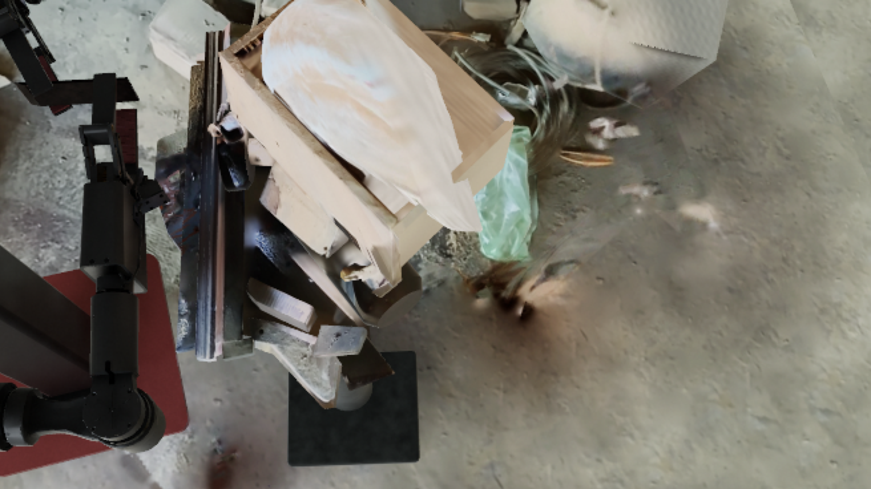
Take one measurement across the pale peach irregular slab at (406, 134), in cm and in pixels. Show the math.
Actual span ≈ 26.8 cm
Edge pixels: (282, 10), (474, 203)
Apparent span = √((474 − 282)² + (203 − 10)²) = 272 px
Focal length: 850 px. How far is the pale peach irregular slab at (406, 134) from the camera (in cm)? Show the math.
Depth = focal length × actual span ÷ apparent span = 850 × 26.8 ÷ 272 = 83.8 cm
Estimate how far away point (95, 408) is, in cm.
84.8
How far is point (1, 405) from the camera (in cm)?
86.0
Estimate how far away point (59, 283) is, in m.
2.12
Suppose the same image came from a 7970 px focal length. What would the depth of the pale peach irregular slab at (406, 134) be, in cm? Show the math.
Depth = focal length × actual span ÷ apparent span = 7970 × 26.8 ÷ 272 = 785.3 cm
